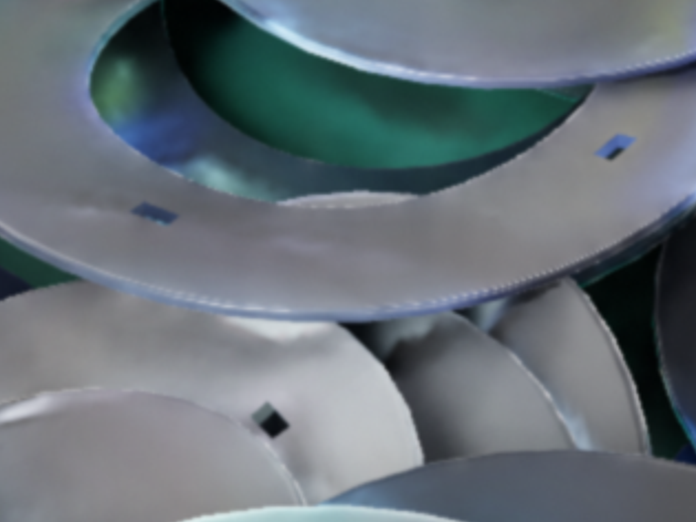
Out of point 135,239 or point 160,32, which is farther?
point 160,32

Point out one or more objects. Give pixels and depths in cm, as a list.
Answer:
- flat ring [5, 89]: 59.6 cm

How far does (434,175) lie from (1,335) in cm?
5.7

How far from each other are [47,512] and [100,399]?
14 millimetres

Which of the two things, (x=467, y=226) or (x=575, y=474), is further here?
(x=467, y=226)

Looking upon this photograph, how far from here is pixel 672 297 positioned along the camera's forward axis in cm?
59.8

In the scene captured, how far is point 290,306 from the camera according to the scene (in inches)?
21.89

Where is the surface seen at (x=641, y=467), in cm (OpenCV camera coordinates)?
(2.8, 2.0, 52.1)

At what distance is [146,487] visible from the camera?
552mm

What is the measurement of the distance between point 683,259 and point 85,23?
7.2 cm

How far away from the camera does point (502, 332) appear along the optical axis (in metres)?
0.561

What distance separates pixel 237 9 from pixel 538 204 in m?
0.051

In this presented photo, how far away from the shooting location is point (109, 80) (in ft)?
2.043

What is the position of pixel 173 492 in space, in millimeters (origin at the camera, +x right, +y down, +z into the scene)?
(-18, 23, 549)

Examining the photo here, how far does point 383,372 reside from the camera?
1.809ft

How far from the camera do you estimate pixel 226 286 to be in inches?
22.04

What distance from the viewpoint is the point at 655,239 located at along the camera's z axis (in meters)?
0.603

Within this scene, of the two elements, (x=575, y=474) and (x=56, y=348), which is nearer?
(x=575, y=474)
